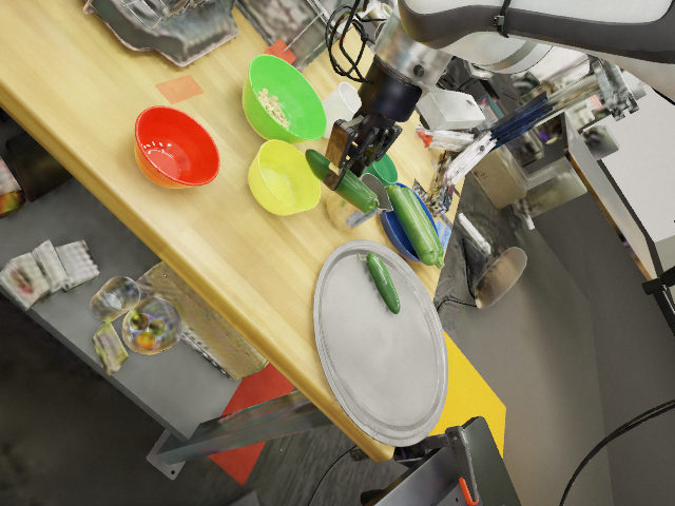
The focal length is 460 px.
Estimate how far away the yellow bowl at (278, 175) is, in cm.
67.8
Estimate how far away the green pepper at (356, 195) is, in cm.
64.6
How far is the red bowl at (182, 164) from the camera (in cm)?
58.9
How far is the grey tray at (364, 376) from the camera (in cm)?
72.6
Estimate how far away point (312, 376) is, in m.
0.633
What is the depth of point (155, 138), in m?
0.590
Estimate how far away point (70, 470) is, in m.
1.035
